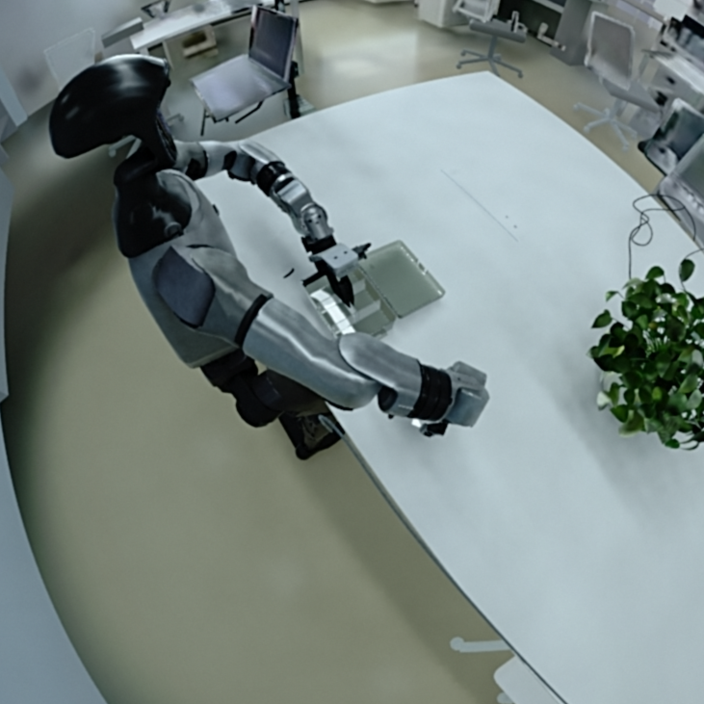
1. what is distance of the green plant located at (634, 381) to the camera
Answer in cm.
46.8 cm
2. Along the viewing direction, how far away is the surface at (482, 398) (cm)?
40.9 cm
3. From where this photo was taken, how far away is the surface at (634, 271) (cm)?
78.8 cm
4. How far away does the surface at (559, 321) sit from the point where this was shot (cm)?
73.5 cm
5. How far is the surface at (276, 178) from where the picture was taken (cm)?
60.4 cm
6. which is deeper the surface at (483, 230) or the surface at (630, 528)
The surface at (483, 230)
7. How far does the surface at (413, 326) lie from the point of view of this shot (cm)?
73.8 cm
